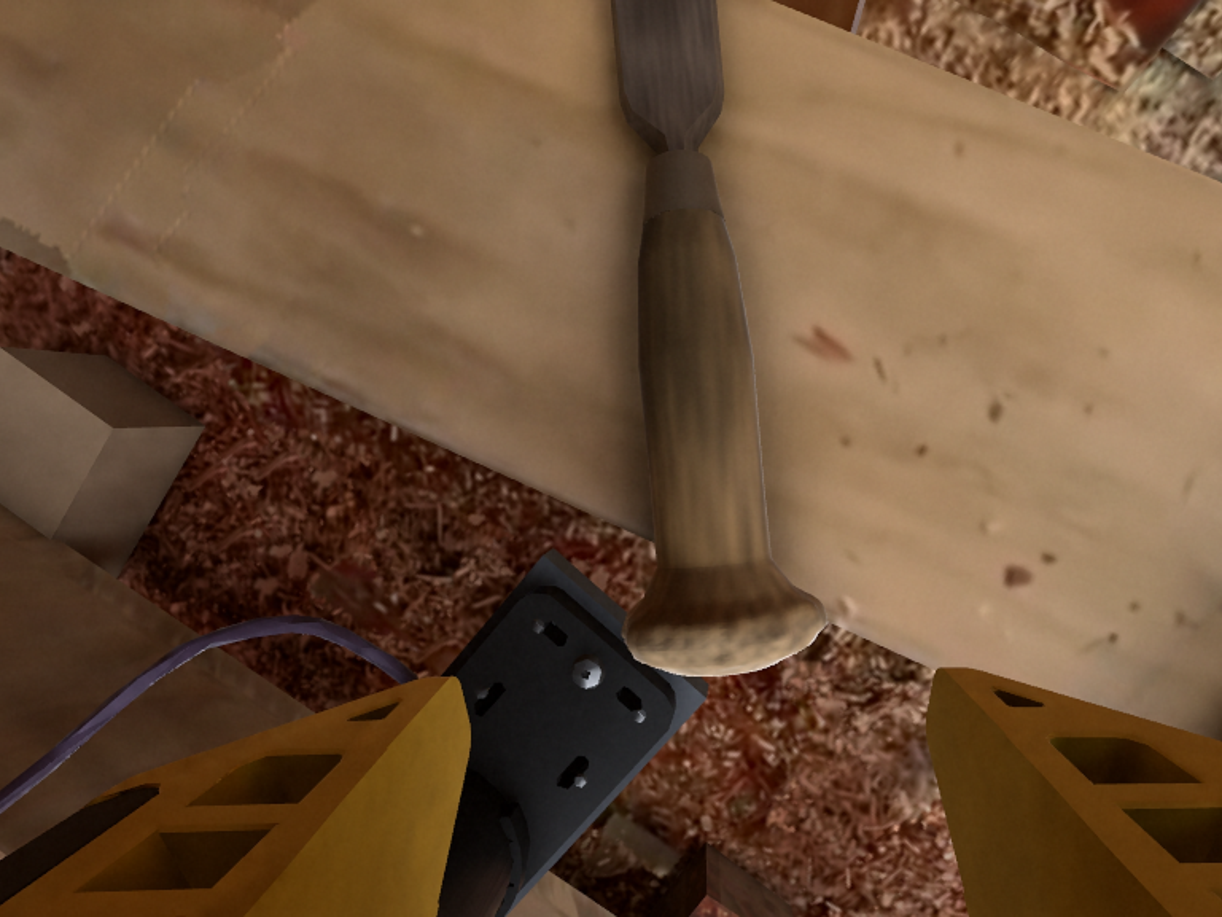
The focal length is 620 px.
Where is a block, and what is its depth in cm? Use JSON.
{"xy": [66, 408], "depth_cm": 38.8}
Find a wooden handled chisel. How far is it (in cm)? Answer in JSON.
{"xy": [705, 486], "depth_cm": 15.0}
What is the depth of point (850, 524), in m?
0.18
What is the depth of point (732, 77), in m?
0.18
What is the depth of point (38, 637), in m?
0.34
